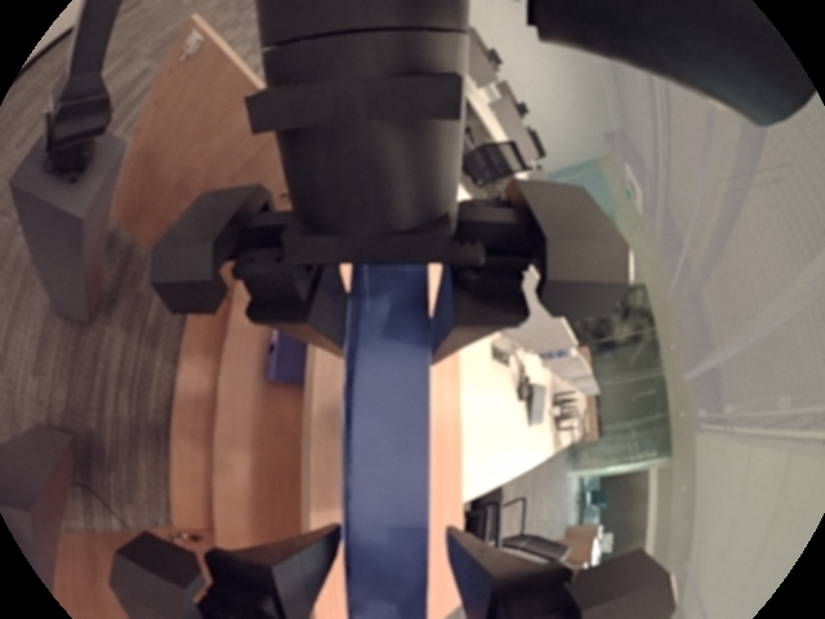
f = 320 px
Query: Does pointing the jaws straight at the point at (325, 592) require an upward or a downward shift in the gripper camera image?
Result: In the picture, down.
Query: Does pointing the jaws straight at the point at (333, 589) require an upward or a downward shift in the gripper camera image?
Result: In the picture, down.
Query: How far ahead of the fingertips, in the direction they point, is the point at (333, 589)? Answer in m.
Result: Looks like 0.176 m.
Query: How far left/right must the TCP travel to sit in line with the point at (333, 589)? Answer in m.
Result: Looks like 0.096 m to the left.
